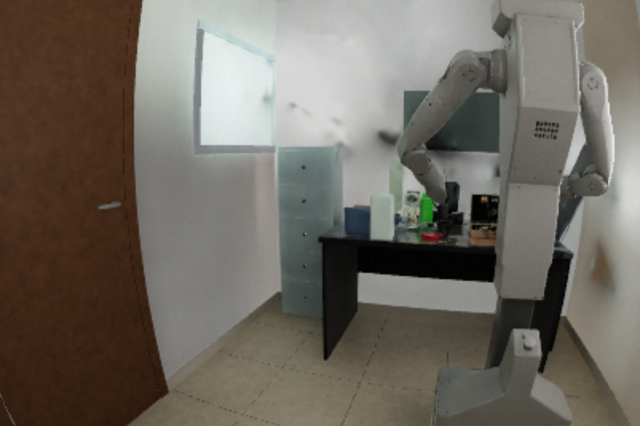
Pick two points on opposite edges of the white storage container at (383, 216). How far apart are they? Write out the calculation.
True span ≈ 23.0 cm
Endpoints: (383, 193), (383, 240)
Span in the image = 240 - 193 = 47 px
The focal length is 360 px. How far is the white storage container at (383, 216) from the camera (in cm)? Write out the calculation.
Depth = focal length · true span / span in the image = 360 · 23.0 / 47 = 176.2 cm
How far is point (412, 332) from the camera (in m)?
2.30
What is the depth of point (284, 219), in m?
2.46
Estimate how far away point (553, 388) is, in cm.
102.7
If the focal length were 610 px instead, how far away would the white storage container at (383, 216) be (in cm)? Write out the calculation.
Depth = focal length · true span / span in the image = 610 · 23.0 / 47 = 298.5 cm
